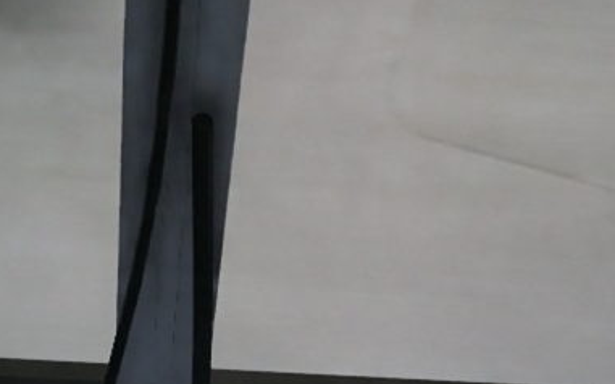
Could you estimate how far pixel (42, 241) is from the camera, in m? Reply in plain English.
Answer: The range from the camera to pixel (42, 241) is 1.24 m.
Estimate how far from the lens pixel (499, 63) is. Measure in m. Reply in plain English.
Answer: Pixel (499, 63) is at a depth of 1.32 m.
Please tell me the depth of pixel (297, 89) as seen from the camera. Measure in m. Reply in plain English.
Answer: Pixel (297, 89) appears at a camera distance of 1.30 m.
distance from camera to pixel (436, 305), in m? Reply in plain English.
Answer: The depth of pixel (436, 305) is 1.24 m.
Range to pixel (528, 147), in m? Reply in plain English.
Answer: In camera coordinates, pixel (528, 147) has a depth of 1.29 m.
